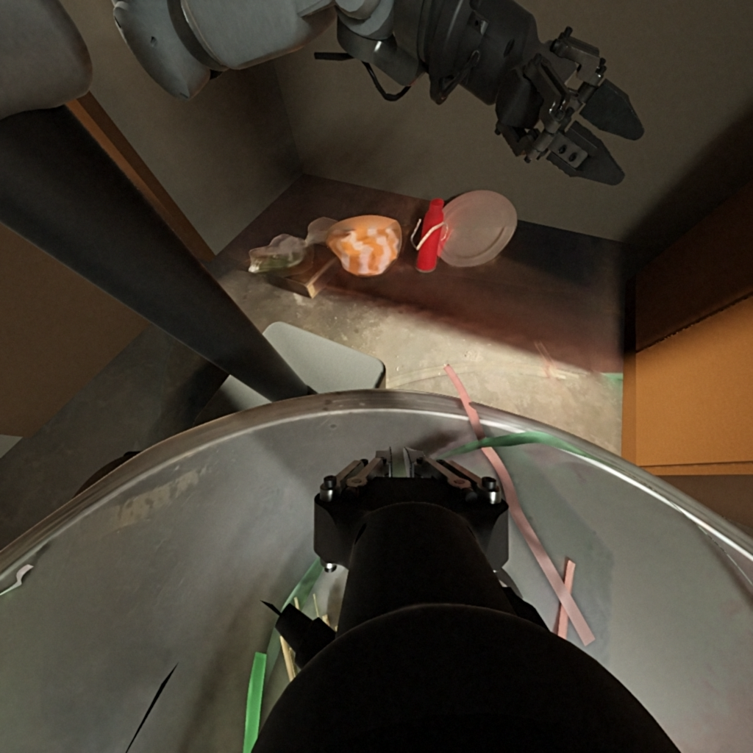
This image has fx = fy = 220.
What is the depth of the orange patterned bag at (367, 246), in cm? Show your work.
Actual size ~ 46.1 cm
Opposite edges: (327, 246), (400, 246)
Size in pixels = 400 - 327 = 73 px
Distance = focal length * actual size / size in pixels = 220 * 46.1 / 73 = 138.9 cm
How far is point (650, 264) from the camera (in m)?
1.22
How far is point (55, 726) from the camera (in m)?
0.18
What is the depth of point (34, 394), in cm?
107.5
